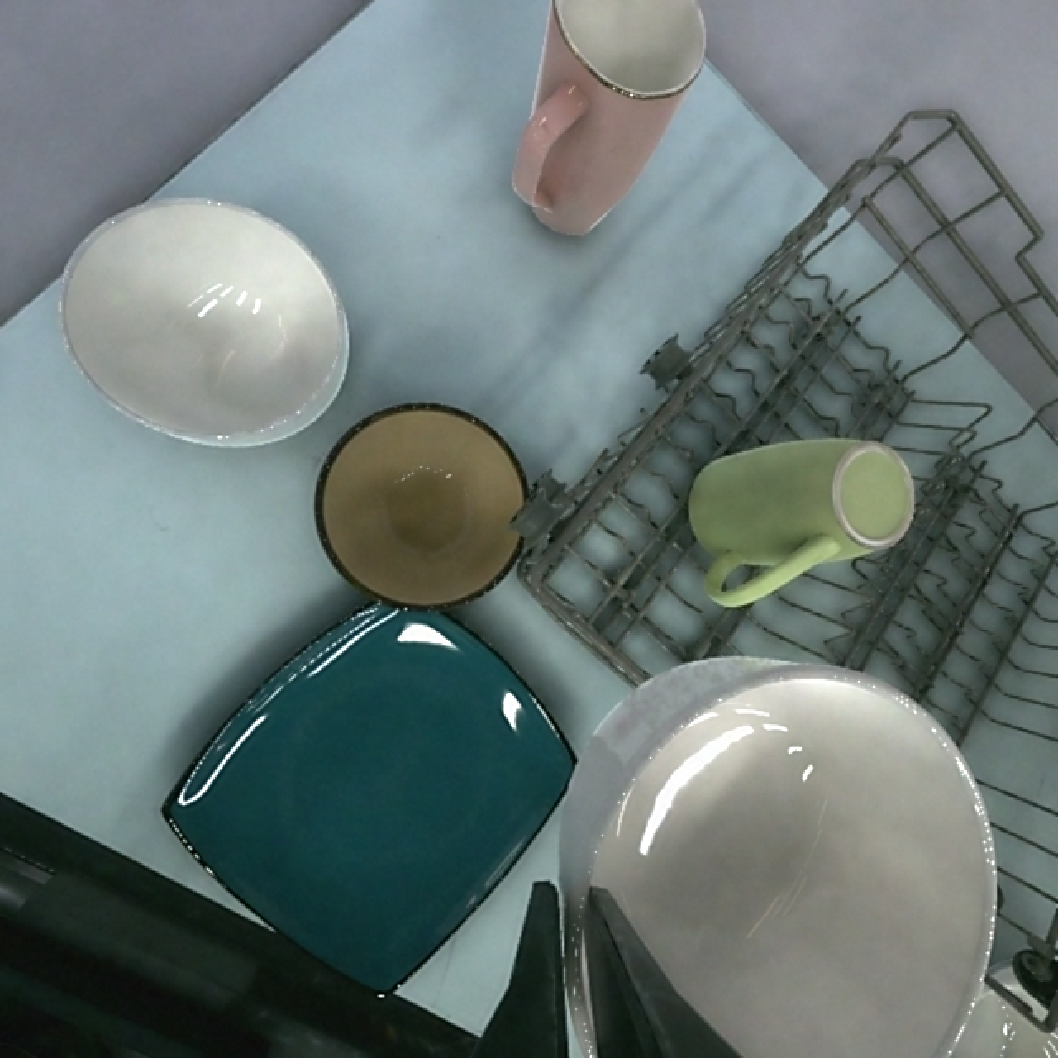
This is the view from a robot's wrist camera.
the yellow-green mug near (862, 498) width estimate = 3.0 inches
